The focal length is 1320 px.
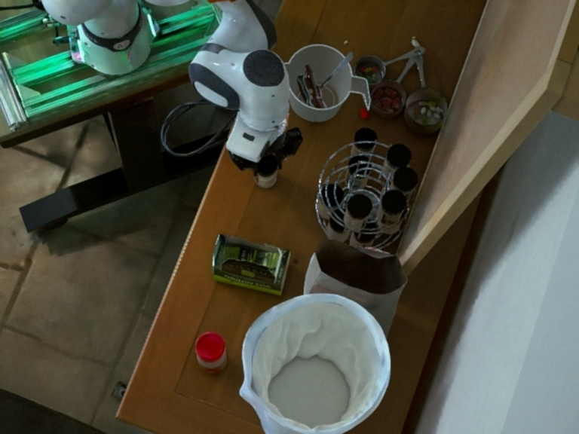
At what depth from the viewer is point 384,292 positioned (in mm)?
2380

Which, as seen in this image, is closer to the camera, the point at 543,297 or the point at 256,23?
the point at 543,297

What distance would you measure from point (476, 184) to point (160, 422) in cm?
88.7

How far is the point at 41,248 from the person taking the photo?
343.7 centimetres

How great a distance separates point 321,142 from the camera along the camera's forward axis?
2.61 meters

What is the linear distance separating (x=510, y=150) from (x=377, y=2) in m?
1.08

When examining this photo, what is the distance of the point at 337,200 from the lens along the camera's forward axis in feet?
8.09

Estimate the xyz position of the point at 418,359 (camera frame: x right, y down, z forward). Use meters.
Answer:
(0.243, 0.269, 2.493)

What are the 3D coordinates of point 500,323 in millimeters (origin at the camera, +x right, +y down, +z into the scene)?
(289, 146, 1804)

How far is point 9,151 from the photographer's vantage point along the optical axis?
11.517 feet

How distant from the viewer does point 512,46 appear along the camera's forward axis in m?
1.98

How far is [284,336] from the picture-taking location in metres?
2.29

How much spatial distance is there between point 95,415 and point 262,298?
978mm

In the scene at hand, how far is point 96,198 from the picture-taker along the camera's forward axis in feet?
10.95

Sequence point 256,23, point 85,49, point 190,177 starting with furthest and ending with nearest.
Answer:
point 190,177
point 85,49
point 256,23

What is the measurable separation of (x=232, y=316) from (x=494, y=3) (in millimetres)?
784

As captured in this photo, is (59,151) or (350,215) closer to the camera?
(350,215)

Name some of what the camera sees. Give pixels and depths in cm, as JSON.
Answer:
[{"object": "wire spice rack", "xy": [372, 194], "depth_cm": 257.7}, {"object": "green black box", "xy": [272, 264], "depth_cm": 248.5}, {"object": "white bucket", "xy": [340, 379], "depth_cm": 246.2}, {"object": "snack wrapper", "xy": [307, 82], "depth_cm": 256.3}]
